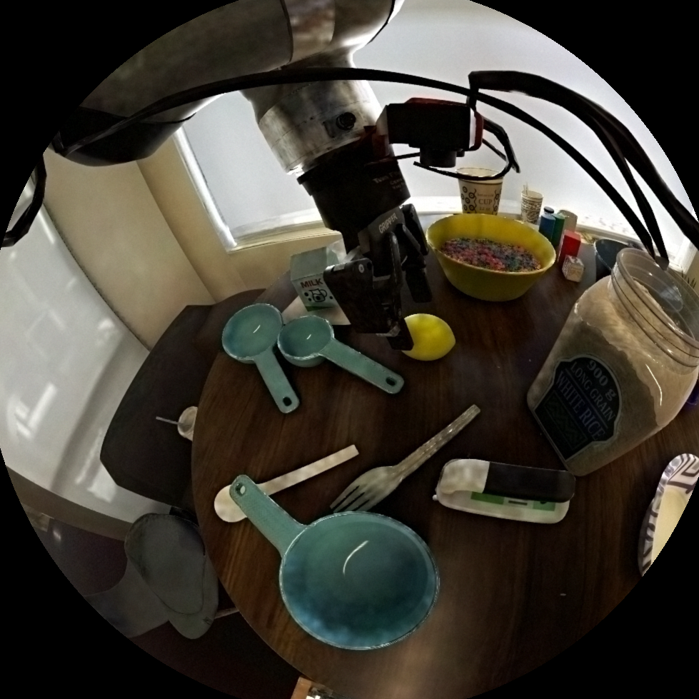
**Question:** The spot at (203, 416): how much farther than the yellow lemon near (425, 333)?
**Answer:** 4.8 cm

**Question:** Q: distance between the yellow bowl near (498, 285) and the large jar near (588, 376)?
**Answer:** 16.1 cm

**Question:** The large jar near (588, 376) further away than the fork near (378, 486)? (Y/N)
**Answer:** N

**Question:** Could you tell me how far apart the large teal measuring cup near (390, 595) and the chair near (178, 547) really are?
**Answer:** 111.9 cm

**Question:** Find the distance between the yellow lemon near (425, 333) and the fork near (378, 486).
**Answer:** 13.6 cm

